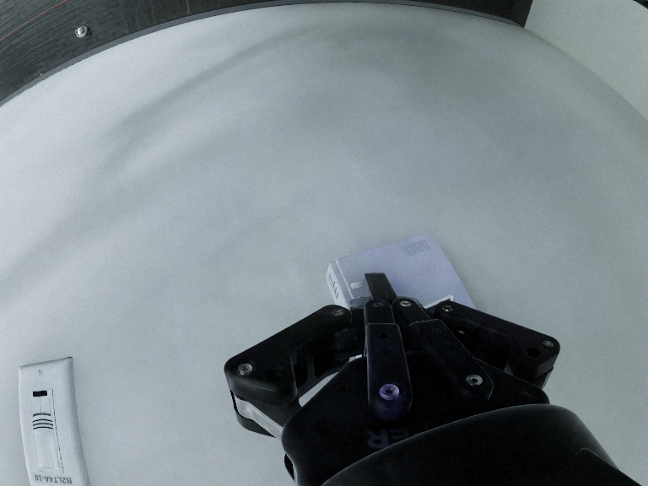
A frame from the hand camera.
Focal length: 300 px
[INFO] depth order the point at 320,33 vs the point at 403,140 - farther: the point at 320,33
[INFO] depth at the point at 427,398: 7.5 cm
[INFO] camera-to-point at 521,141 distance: 33.7 cm
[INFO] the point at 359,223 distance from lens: 24.7 cm
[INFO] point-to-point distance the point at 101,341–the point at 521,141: 51.9 cm
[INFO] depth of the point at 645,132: 49.0 cm
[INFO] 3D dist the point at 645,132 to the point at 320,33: 100.6 cm
